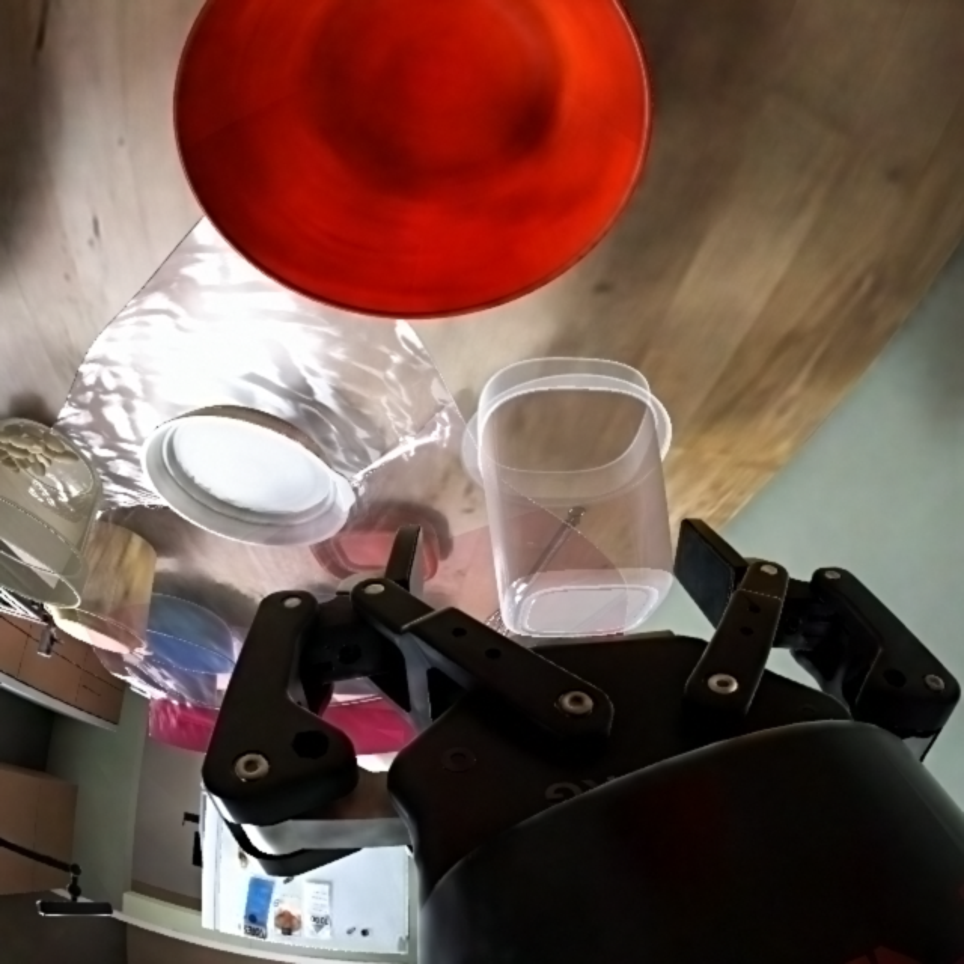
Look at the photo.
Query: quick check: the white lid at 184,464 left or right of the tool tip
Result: Left.
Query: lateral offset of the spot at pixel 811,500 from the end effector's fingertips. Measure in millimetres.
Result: Right 136 millimetres.
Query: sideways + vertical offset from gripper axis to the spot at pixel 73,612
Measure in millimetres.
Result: Left 253 millimetres and down 64 millimetres.
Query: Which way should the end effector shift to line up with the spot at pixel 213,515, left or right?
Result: Left.
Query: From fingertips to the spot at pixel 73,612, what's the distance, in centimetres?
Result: 26.2 centimetres.
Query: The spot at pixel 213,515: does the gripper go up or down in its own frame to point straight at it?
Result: Down.
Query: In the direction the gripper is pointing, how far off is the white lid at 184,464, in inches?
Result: 1.7 inches.
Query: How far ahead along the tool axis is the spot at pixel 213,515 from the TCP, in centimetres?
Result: 5.5 centimetres.
